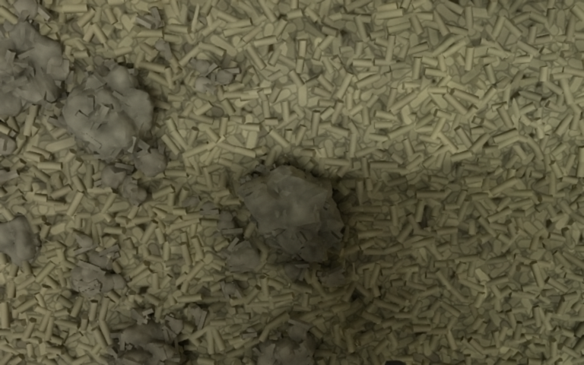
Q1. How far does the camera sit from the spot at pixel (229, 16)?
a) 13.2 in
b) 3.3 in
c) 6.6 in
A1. c

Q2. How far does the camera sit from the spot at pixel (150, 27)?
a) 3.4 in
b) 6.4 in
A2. b

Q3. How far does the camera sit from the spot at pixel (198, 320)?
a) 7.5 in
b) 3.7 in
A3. a

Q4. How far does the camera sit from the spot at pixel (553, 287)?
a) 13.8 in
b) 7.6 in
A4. b

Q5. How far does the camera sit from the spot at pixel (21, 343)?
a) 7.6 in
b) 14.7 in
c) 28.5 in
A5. a

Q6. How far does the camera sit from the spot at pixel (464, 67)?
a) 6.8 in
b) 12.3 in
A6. a

